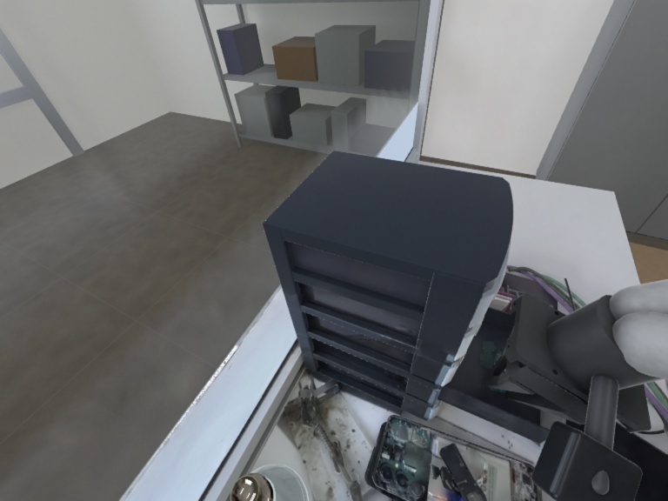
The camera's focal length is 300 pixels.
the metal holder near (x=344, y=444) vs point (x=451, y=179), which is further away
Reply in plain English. The metal holder near (x=344, y=444), it's more distant.
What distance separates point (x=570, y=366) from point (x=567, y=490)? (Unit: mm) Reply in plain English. 80 mm
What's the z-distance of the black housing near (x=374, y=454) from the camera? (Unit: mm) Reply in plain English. Roughly 336 mm from the viewpoint.
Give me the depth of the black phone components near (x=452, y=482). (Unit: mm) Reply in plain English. 308 mm from the camera.
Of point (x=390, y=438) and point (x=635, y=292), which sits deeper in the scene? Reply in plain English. Point (x=390, y=438), it's more distant.
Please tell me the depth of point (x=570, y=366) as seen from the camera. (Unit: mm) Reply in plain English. Approximately 219 mm.
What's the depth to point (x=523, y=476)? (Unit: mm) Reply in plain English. That's 311 mm.
